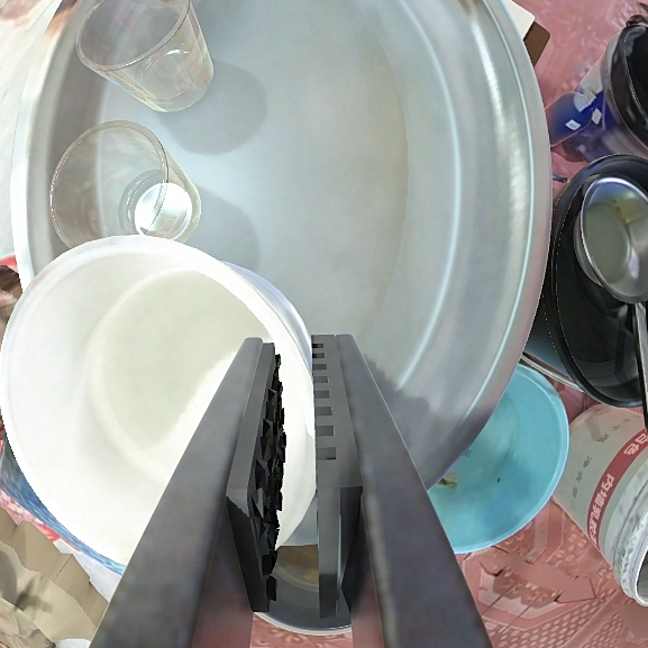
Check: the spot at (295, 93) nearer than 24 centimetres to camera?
yes
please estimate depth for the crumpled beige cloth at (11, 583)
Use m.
Approximately 0.169 metres.
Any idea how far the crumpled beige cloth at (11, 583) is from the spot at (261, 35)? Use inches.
Roughly 14.7 inches.
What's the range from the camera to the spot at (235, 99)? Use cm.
Somewhere near 16.3 centimetres.
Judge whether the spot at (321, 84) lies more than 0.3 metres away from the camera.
no
